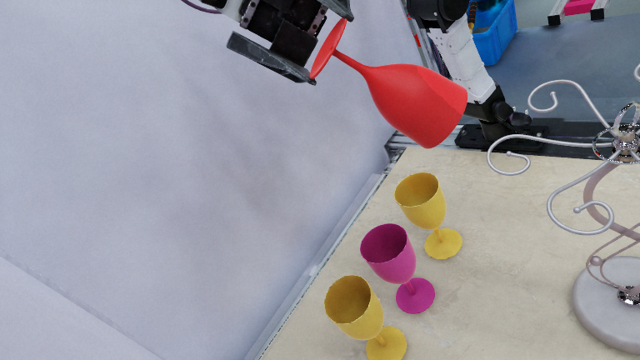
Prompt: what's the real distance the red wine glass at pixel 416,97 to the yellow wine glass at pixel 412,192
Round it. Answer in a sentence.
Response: The red wine glass at pixel 416,97 and the yellow wine glass at pixel 412,192 sit about 36 centimeters from each other.

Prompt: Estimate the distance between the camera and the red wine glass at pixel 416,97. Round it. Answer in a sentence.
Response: Judging by eye, the red wine glass at pixel 416,97 is 44 centimeters from the camera.

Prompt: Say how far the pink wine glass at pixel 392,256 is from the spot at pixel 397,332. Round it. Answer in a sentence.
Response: The actual distance between the pink wine glass at pixel 392,256 and the spot at pixel 397,332 is close to 14 centimeters.

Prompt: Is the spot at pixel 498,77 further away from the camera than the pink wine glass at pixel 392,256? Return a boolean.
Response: true

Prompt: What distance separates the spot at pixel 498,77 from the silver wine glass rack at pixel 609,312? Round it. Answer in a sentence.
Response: As the crow flies, the spot at pixel 498,77 to the silver wine glass rack at pixel 609,312 is 73 centimeters.

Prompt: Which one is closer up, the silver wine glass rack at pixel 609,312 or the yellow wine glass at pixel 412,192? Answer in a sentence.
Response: For the silver wine glass rack at pixel 609,312 versus the yellow wine glass at pixel 412,192, closer to the camera is the silver wine glass rack.

